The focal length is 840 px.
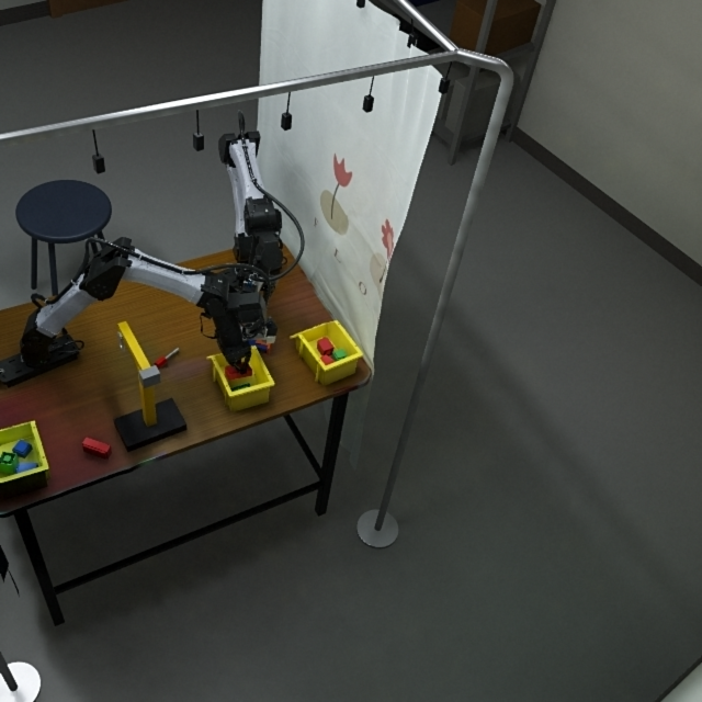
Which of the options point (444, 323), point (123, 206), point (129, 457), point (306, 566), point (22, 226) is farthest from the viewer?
point (123, 206)

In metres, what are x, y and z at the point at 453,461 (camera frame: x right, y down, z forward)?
(0.364, 0.391, 2.964)

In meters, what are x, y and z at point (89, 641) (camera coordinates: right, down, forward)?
(-0.753, 0.835, 2.404)

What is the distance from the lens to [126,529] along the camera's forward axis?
8.676ft

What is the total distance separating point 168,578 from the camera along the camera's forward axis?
8.381 feet

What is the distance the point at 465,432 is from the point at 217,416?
1.245 metres

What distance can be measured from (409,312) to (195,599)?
1463 mm

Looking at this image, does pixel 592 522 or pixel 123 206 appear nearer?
pixel 592 522

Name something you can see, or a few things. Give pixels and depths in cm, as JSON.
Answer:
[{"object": "yellow bin", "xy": [304, 342], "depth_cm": 215.4}, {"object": "yellow stand", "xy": [166, 419], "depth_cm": 201.4}]

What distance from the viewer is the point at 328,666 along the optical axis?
243.8 centimetres

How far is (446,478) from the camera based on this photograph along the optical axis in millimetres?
2912

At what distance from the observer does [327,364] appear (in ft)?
7.124

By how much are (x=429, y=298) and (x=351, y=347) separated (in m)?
1.365

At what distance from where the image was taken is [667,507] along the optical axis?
2.944m

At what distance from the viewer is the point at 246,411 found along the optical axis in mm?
2087

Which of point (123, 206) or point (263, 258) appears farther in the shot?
point (123, 206)

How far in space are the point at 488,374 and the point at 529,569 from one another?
818 millimetres

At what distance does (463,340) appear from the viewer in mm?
3353
